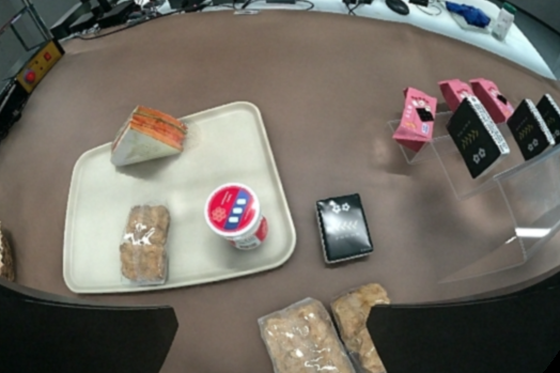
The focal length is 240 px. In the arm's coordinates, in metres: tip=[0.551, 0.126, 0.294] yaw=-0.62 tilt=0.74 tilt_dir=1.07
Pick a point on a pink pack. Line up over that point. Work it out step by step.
Pink pack: pixel (416, 128)
Spot straight below the gripper: (288, 299)
Gap right in the image: about 0.173 m
Gap up in the image: about 0.183 m
Image right, in the arm's axes = (cos(yaw), sin(yaw)) = (cos(-0.62), sin(-0.62)) = (0.814, -0.581)
Image up, in the arm's axes = (-sin(yaw), cos(yaw)) = (0.581, 0.814)
Move = gap right * image right + gap up * image up = 0.173 * (0.814, -0.581) + 0.183 * (0.581, 0.814) = (0.247, 0.048) m
Goal = tip + move = (0.551, 0.126) + (0.247, 0.048) = (0.798, 0.174) m
Distance to move = sqrt(0.247^2 + 0.048^2) = 0.252 m
Already lined up (within 0.02 m)? 0.252 >= 0.02, so no
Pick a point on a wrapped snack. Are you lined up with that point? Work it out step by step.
Wrapped snack: pixel (311, 367)
Spot straight below the gripper: (288, 299)
Gap right in the image: about 0.023 m
Gap up in the image: about -0.071 m
Image right, in the arm's axes = (cos(yaw), sin(yaw)) = (cos(-0.62), sin(-0.62)) = (0.814, -0.581)
Image up, in the arm's axes = (-sin(yaw), cos(yaw)) = (0.581, 0.814)
Move = gap right * image right + gap up * image up = 0.023 * (0.814, -0.581) + (-0.071) * (0.581, 0.814) = (-0.023, -0.071) m
Goal = tip + move = (0.551, 0.126) + (-0.023, -0.071) = (0.528, 0.055) m
Distance to move = sqrt((-0.023)^2 + (-0.071)^2) = 0.075 m
Lined up (within 0.02 m)? 0.075 >= 0.02, so no
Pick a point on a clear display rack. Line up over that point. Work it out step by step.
Clear display rack: pixel (529, 203)
Spot straight below the gripper: (288, 299)
Gap right in the image: about 0.215 m
Gap up in the image: about 0.038 m
Image right, in the arm's axes = (cos(yaw), sin(yaw)) = (cos(-0.62), sin(-0.62)) = (0.814, -0.581)
Image up, in the arm's axes = (-sin(yaw), cos(yaw)) = (0.581, 0.814)
Move = gap right * image right + gap up * image up = 0.215 * (0.814, -0.581) + 0.038 * (0.581, 0.814) = (0.197, -0.094) m
Goal = tip + move = (0.551, 0.126) + (0.197, -0.094) = (0.748, 0.032) m
Distance to move = sqrt(0.197^2 + (-0.094)^2) = 0.218 m
Already lined up (within 0.02 m)? 0.218 >= 0.02, so no
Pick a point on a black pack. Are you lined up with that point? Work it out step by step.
Black pack: pixel (485, 145)
Spot straight below the gripper: (288, 299)
Gap right in the image: about 0.205 m
Gap up in the image: about 0.109 m
Image right, in the arm's axes = (cos(yaw), sin(yaw)) = (cos(-0.62), sin(-0.62)) = (0.814, -0.581)
Image up, in the arm's axes = (-sin(yaw), cos(yaw)) = (0.581, 0.814)
Move = gap right * image right + gap up * image up = 0.205 * (0.814, -0.581) + 0.109 * (0.581, 0.814) = (0.230, -0.030) m
Goal = tip + move = (0.551, 0.126) + (0.230, -0.030) = (0.781, 0.096) m
Distance to move = sqrt(0.230^2 + (-0.030)^2) = 0.232 m
Lined up (within 0.02 m)? 0.232 >= 0.02, so no
